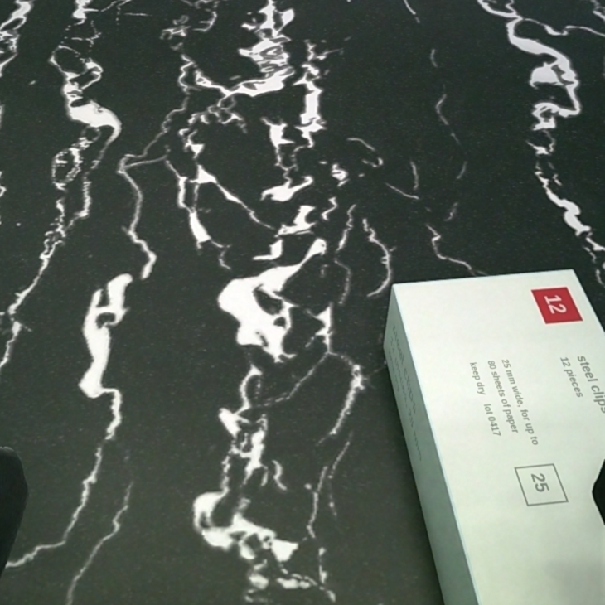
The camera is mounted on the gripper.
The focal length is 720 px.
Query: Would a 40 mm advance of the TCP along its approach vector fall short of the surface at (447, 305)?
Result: Yes
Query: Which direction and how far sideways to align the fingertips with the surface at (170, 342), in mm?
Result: 45 mm left or so.
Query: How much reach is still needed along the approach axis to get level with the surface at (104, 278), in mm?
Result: The surface at (104, 278) is 127 mm ahead.
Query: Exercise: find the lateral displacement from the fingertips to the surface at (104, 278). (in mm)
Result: 72 mm left.
